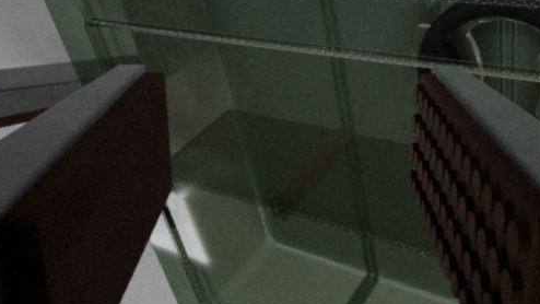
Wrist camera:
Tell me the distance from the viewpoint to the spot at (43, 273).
54 mm
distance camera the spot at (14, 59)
294 mm
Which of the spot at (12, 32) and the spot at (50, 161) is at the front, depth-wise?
the spot at (50, 161)
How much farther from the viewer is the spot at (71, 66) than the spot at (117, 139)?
127 mm
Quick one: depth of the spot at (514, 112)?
76 mm
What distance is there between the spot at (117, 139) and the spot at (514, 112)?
47 mm
